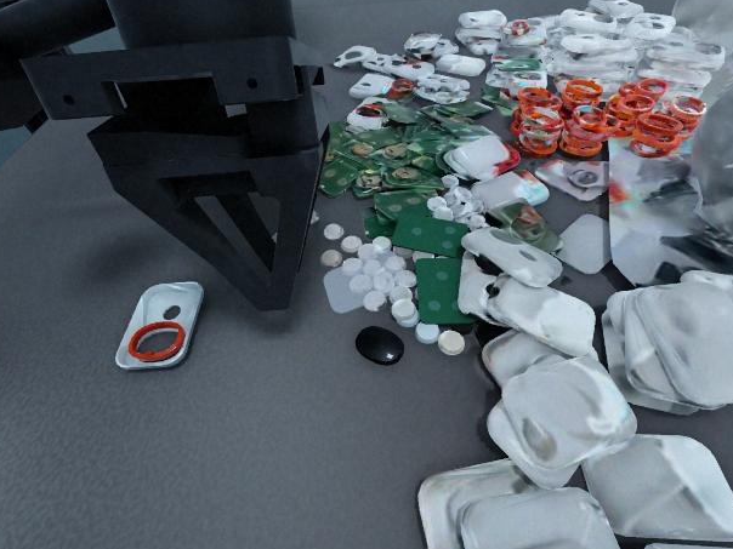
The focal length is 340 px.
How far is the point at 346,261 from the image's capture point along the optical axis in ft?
0.707

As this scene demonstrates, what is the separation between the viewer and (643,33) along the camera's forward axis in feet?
0.996

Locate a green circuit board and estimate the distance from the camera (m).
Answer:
[441,287], 0.196 m

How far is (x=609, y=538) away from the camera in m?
0.116

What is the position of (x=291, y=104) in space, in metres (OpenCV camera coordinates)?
(-0.022, -0.051, 0.102)

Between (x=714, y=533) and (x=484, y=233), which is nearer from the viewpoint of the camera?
(x=714, y=533)

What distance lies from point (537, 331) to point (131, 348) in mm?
208

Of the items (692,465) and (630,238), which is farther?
(630,238)

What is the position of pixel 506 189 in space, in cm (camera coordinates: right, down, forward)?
(10.1, -6.1, 24.3)

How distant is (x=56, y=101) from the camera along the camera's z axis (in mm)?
85

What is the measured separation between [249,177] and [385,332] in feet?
0.339

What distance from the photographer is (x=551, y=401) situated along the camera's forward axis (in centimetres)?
13.6

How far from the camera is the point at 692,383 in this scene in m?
0.133

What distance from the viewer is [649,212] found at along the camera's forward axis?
0.214 m

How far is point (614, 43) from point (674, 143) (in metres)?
0.115

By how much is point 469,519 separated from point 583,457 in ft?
0.164

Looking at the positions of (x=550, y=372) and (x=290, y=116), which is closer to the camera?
(x=290, y=116)

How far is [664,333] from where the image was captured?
144 millimetres
